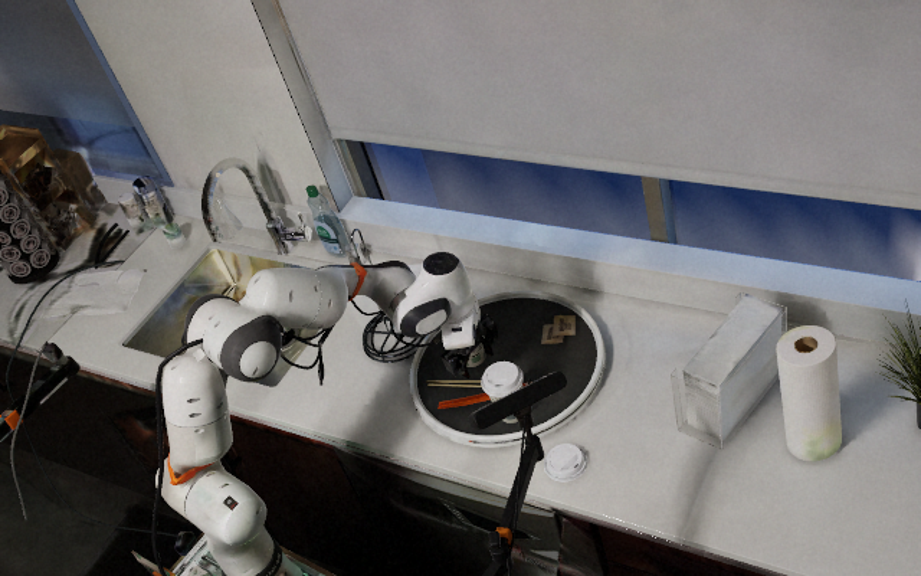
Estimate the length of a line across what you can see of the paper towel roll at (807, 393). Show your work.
Actual size ≈ 10.2 cm
Edge pixels: (781, 396), (838, 390)
Size in the image = √((838 - 781)² + (396 - 390)²) = 57 px
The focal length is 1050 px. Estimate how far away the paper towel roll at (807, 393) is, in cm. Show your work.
Distance from the camera = focal length × actual size / size in the image = 1050 × 10.2 / 57 = 187.9 cm
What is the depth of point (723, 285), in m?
2.31
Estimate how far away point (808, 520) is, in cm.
194.8
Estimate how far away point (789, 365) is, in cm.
187.0
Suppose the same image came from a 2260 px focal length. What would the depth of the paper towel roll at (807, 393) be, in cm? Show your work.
Distance from the camera = focal length × actual size / size in the image = 2260 × 10.2 / 57 = 404.4 cm
